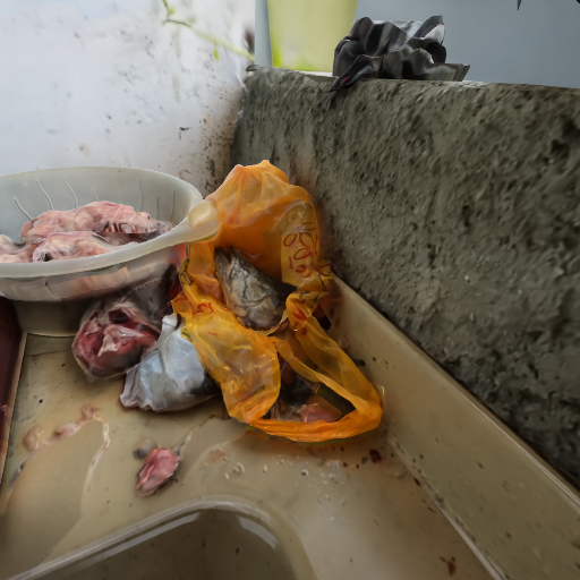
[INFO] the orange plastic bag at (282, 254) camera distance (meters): 0.340
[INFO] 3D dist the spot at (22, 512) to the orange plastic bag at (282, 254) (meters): 0.269
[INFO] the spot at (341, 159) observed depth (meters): 0.328
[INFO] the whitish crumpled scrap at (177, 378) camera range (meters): 0.279
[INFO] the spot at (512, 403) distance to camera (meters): 0.214
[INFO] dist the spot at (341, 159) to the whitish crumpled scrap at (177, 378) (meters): 0.245
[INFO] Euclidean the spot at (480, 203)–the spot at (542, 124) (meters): 0.048
